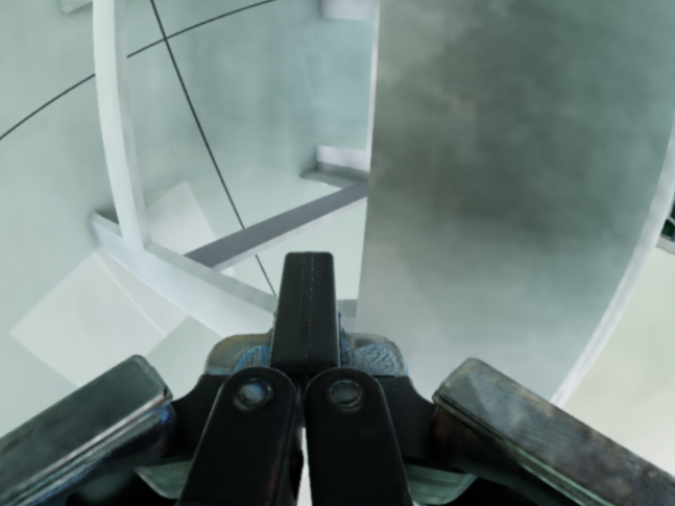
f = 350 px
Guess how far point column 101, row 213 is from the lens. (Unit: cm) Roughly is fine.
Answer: About 32 centimetres.
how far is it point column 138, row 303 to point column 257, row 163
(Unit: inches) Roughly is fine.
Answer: About 10 inches.
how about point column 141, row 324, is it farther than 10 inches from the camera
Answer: Yes.
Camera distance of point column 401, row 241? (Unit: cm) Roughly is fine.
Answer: About 11 centimetres.
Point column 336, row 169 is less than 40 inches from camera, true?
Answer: Yes.
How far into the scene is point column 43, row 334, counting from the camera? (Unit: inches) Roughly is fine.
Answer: About 12 inches.
